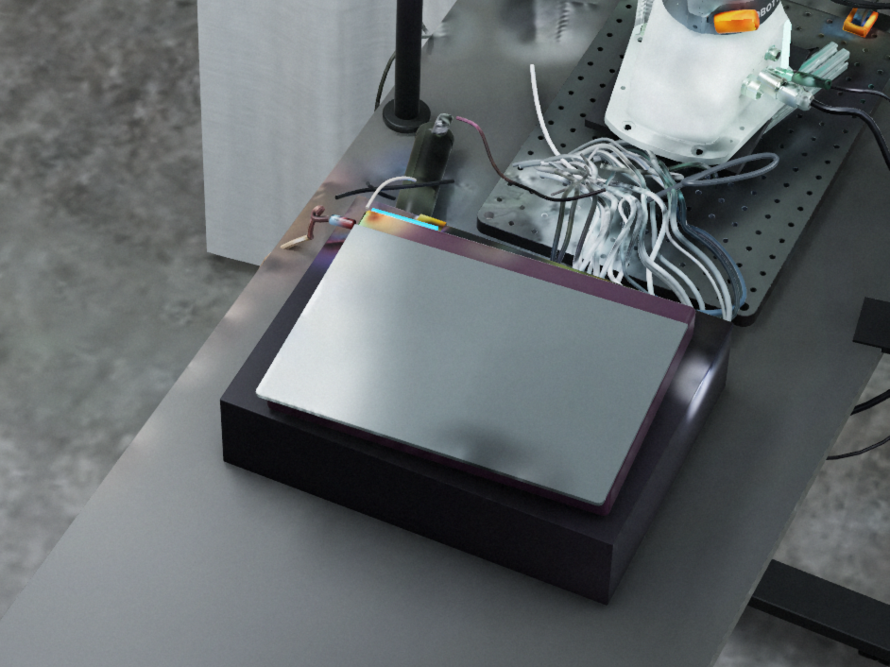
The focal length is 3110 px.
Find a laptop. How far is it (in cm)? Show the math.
Position in the image: (439, 385)
Opposite edges: (308, 302), (655, 414)
Size in pixels = √((655 - 308)² + (414 - 302)²) = 365 px
Physical size ≈ 34.7 cm
Depth = focal length × physical size / size in pixels = 3110 × 34.7 / 365 = 295.7 cm
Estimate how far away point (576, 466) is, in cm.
280.4
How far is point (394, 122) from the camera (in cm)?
328.9
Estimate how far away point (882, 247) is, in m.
3.169
